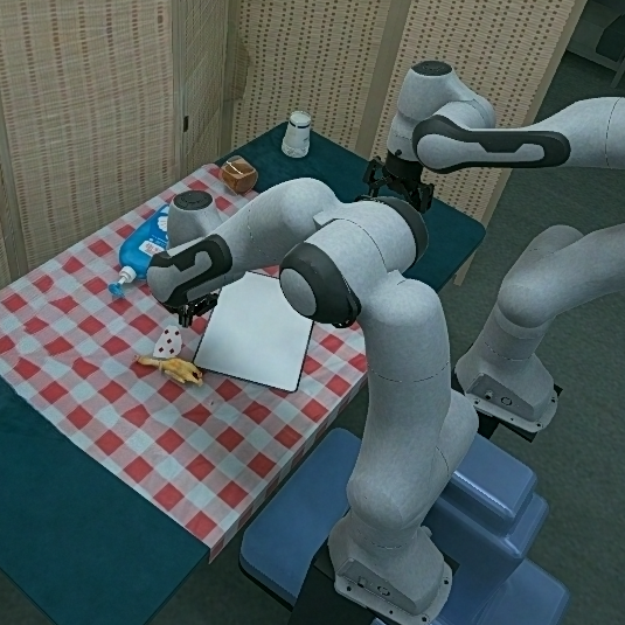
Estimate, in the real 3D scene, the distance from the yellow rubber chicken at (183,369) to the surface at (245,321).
0.21 meters
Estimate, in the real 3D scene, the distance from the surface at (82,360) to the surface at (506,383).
0.87 meters
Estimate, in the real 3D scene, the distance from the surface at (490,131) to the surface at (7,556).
1.06 meters
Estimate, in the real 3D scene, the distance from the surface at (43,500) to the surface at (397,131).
0.92 meters
